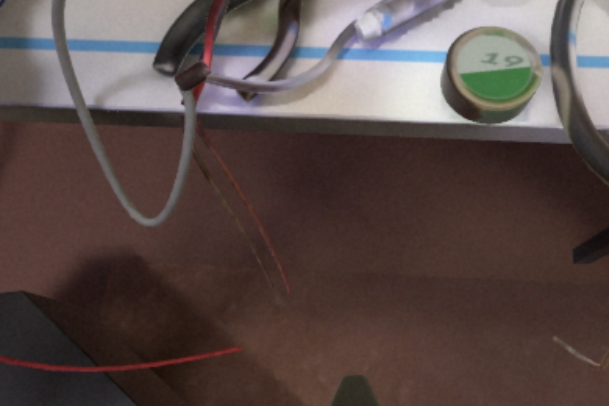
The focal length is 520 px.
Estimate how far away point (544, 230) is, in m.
1.08
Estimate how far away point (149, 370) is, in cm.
94.6
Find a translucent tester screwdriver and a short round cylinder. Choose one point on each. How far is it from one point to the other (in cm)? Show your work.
Translucent tester screwdriver: at (397, 16), depth ≈ 28.9 cm
Short round cylinder: at (486, 80), depth ≈ 26.3 cm
Difference across the image ≈ 6.0 cm
Depth difference = 28.9 - 26.3 = 2.6 cm
Total distance = √(difference across the image² + depth difference²) = √(6.0² + 2.6²) = 6.5 cm
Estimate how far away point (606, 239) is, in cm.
91.6
